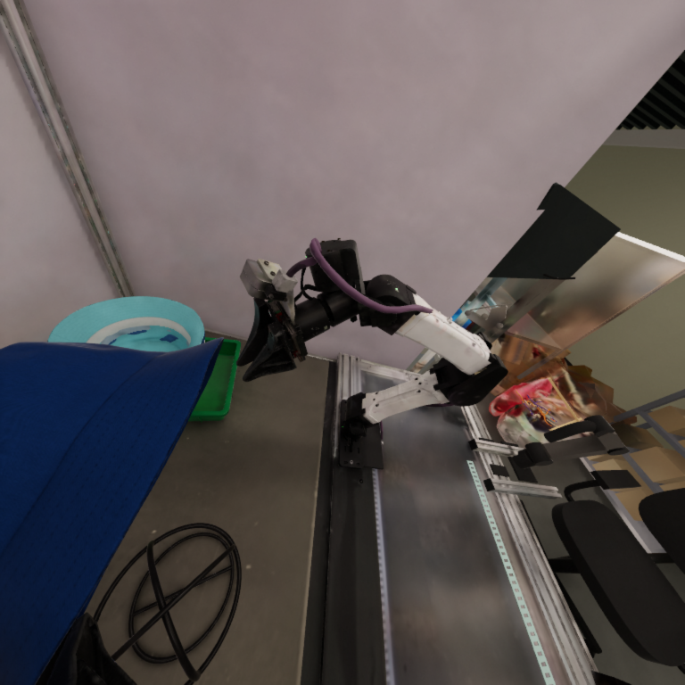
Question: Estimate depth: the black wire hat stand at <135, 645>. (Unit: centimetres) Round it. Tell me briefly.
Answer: About 32 cm.

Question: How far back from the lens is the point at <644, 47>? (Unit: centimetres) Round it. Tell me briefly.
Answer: About 36 cm from the camera.

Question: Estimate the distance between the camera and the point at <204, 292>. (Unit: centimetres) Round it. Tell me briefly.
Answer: 70 cm from the camera.

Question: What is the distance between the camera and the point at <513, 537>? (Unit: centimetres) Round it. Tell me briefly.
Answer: Roughly 60 cm from the viewpoint.

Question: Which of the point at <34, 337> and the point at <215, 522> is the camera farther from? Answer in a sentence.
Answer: It would be the point at <34, 337>.

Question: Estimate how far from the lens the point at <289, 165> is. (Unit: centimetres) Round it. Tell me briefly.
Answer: 47 cm from the camera.

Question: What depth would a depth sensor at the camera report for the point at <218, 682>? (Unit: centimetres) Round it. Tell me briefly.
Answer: Close to 33 cm.

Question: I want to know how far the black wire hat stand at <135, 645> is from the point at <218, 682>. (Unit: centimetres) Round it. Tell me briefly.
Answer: About 14 cm, straight-line.

